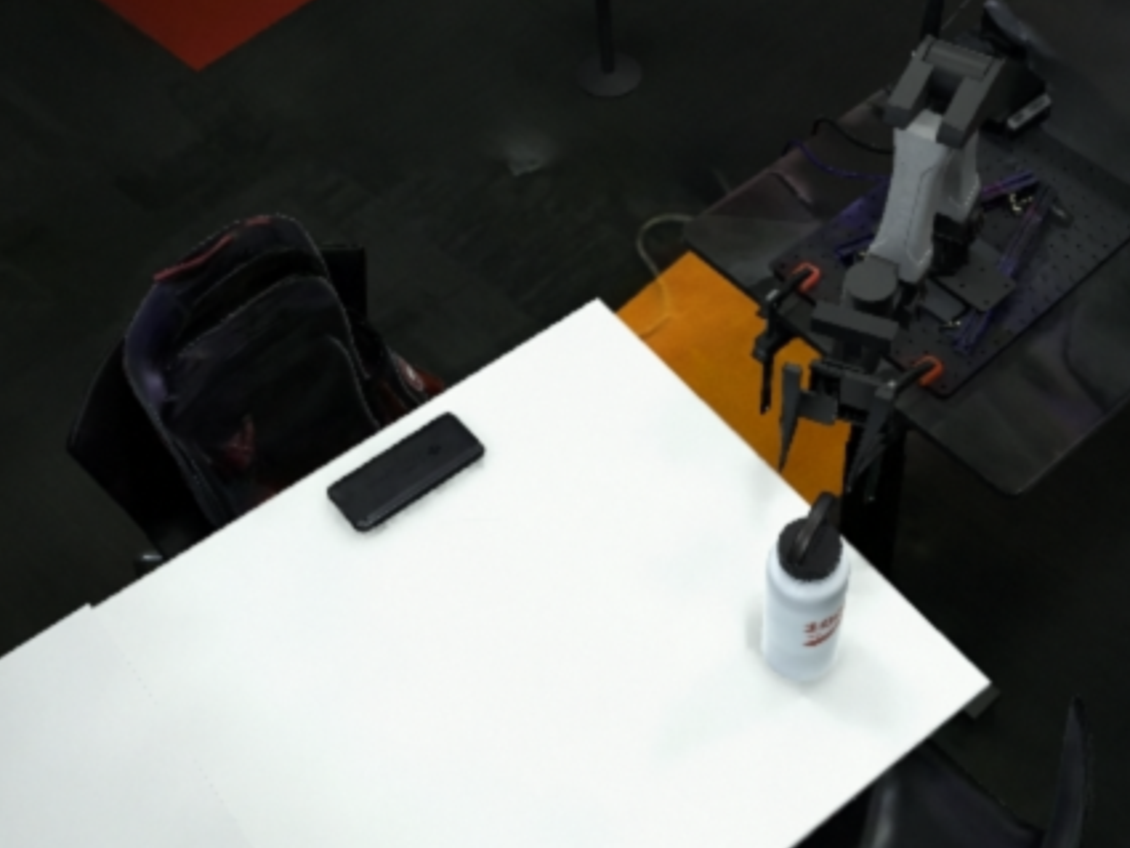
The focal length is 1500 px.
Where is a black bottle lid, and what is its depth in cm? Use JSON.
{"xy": [812, 556], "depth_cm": 157.2}
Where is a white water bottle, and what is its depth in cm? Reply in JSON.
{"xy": [801, 639], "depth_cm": 166.3}
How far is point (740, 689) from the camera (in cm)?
174.6
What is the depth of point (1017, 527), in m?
2.717
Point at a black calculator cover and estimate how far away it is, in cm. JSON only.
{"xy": [373, 506], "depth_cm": 186.4}
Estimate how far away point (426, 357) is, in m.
2.947
